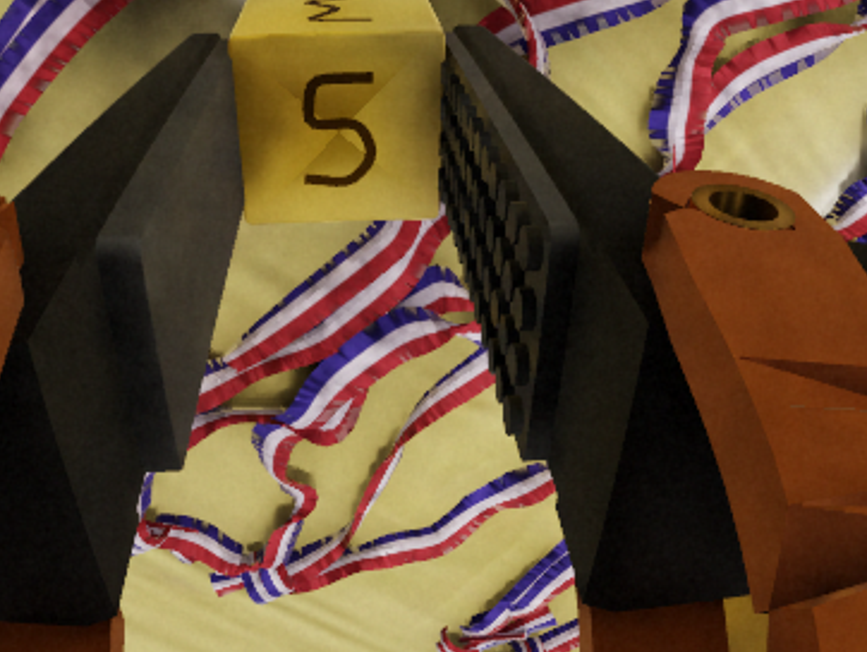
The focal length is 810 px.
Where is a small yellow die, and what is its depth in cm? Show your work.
Location: (358, 89)
Opposite edges: (237, 108), (440, 102)
Size in the image = sqrt((440 - 237)^2 + (108 - 102)^2) = 203 px
Actual size: about 2.5 cm
Distance from the camera = focal length * actual size / size in the image = 810 * 2.5 / 203 = 10.0 cm
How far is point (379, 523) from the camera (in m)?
0.196
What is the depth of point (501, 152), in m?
0.065
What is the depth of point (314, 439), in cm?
16.6
